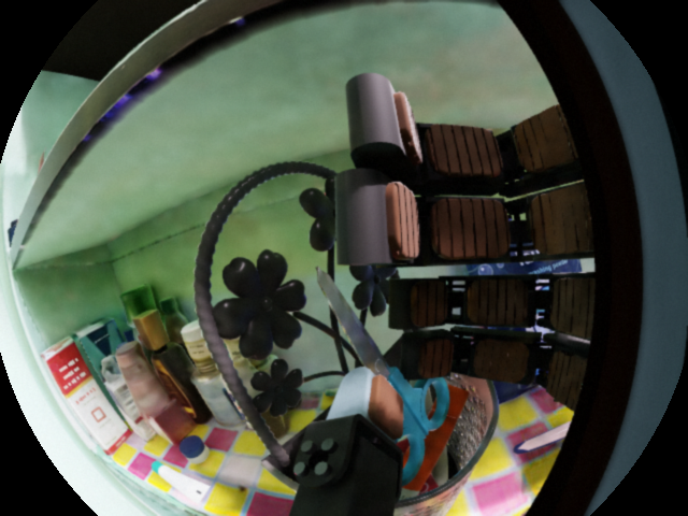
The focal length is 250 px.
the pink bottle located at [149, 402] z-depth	19.3 centimeters
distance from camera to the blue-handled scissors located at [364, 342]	9.2 centimeters
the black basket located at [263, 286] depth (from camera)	9.5 centimeters
